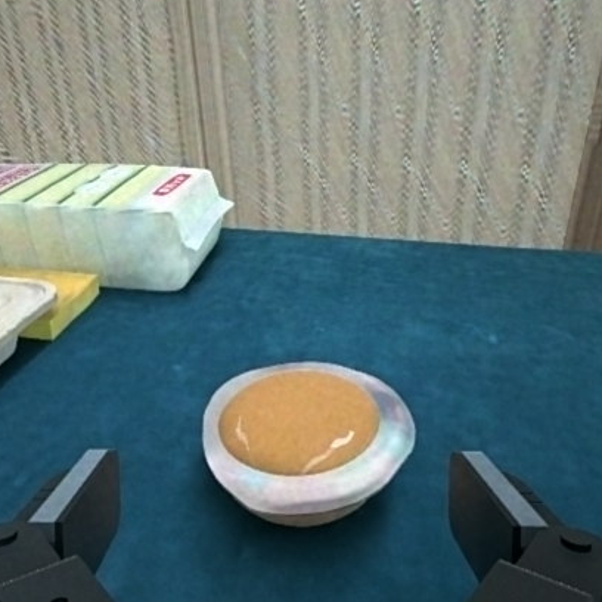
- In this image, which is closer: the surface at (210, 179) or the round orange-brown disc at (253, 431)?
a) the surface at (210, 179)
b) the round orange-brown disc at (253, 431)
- b
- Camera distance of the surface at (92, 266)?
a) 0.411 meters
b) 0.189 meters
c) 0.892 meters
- a
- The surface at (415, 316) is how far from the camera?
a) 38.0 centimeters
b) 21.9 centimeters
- a
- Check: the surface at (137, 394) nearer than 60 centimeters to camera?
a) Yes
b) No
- a
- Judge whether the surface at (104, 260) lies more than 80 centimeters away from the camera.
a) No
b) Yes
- a
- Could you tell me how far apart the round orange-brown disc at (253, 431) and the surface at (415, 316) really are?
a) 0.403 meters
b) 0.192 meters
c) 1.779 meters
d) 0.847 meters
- b
